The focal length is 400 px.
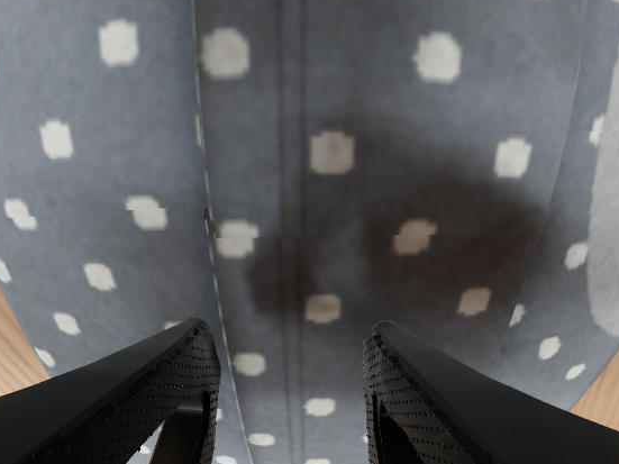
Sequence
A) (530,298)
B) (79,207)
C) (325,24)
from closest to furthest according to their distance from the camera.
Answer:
(325,24) < (79,207) < (530,298)

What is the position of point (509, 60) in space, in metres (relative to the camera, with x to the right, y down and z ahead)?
(0.036, -0.031, 0.061)

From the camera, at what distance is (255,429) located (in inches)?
4.31

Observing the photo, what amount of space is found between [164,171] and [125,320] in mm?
46

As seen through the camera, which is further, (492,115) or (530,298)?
(530,298)

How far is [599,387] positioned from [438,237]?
0.145m

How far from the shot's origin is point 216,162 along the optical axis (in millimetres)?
70

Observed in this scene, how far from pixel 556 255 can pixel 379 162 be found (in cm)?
6.1

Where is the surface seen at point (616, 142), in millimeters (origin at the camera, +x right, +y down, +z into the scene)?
(77, -22, 77)

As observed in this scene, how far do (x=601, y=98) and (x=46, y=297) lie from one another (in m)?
0.151

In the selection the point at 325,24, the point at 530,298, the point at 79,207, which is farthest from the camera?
the point at 530,298

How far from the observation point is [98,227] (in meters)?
0.082

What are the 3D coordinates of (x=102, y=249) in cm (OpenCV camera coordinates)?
(-4.8, 0.4, 8.5)

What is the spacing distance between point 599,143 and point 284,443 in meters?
0.123

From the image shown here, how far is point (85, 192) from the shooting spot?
0.077 meters

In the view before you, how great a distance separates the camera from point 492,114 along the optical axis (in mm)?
66

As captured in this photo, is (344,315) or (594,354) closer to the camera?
(344,315)

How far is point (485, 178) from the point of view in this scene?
73 millimetres

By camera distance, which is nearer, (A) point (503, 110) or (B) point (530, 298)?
(A) point (503, 110)

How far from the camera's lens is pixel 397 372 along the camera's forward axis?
0.048 metres

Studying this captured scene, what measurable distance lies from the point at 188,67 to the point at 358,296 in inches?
2.29

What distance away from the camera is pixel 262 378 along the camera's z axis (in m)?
0.098

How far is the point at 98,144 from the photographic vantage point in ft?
0.235
